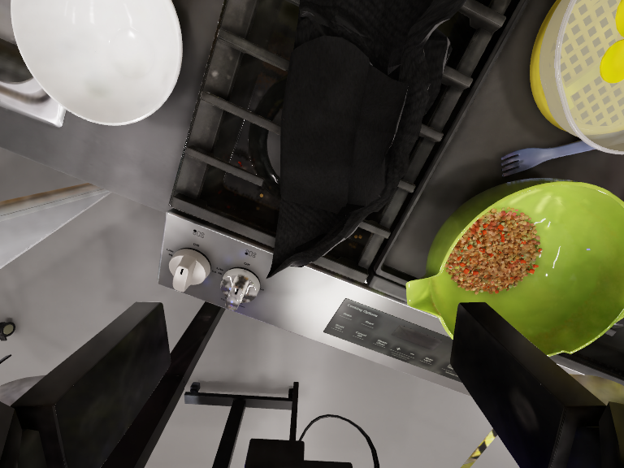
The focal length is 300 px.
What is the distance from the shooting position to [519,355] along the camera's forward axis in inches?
2.43

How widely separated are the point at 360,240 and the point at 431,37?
245 mm

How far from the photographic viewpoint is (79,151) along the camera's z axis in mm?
423

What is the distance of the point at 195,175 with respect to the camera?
347 millimetres

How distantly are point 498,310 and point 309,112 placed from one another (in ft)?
1.03

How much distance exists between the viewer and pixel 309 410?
167.2 cm

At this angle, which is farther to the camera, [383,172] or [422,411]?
[422,411]

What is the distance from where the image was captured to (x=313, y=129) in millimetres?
292

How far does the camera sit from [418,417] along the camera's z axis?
1675 millimetres

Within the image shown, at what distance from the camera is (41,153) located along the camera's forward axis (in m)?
0.42

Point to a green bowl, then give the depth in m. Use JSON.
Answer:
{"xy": [578, 281], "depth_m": 0.325}

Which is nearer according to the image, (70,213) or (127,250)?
(70,213)

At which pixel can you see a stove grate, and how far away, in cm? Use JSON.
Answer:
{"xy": [231, 34], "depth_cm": 28.7}

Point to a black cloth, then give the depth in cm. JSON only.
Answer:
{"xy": [351, 119], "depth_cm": 28.2}

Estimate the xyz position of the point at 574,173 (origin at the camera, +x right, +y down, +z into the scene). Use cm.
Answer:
(29.0, -6.7, 33.1)

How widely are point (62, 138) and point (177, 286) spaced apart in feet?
0.89

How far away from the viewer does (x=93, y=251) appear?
1.40 metres

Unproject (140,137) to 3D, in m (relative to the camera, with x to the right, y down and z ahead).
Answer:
(-0.237, -0.134, 0.416)

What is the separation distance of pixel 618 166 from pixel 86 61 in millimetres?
625

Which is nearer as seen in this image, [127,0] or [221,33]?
[221,33]

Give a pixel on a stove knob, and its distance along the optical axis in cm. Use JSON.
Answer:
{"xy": [188, 262], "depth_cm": 37.1}
